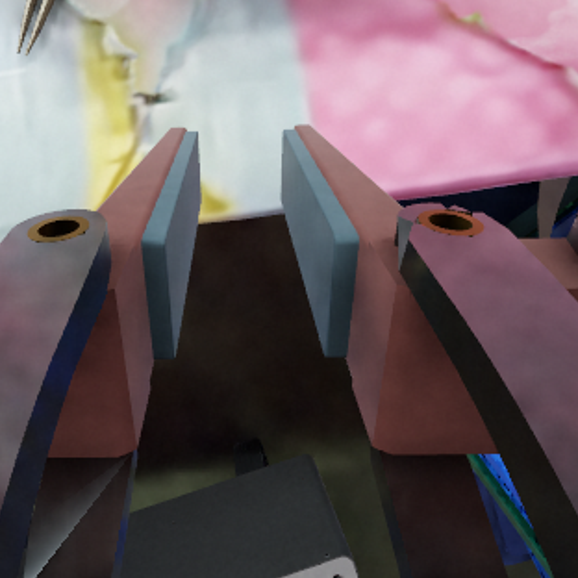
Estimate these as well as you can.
depth from camera for point [206, 314]
Answer in a sentence. The picture puts point [206, 314] at a depth of 83.2 centimeters.
How far off is point [206, 314] from point [256, 347]? Answer in a sentence. Going straight from point [256, 347] to point [206, 314] covers 11.3 centimeters.
Can you tell me which is farther away, point [252, 230] or point [528, 134]? Answer in a sentence. Depth comparison of point [252, 230] and point [528, 134]: the farther is point [252, 230].
For this image, is point [460, 358] less than 2 centimeters away from the camera? No.
How far is point [460, 358] located from point [528, 134]? Answer in a sentence. A straight line from point [460, 358] to point [528, 134] would be 17.0 centimeters long.
Find the distance between point [438, 63] and the camera. Answer in a sentence. The distance from the camera to point [438, 63] is 16.0 centimeters.
Need depth of point [52, 62] from the camera. Answer in a sentence. Along the camera's viewing axis, point [52, 62] is 13.7 centimeters out.
